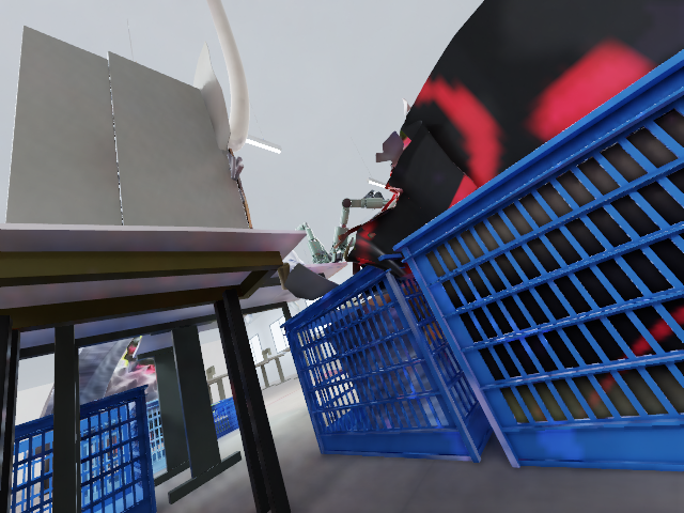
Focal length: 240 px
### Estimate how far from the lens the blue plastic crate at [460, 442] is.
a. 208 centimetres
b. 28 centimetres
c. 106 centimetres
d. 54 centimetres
d

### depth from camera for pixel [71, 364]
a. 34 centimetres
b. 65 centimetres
b

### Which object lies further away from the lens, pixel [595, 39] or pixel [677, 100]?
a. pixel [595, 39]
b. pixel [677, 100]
a

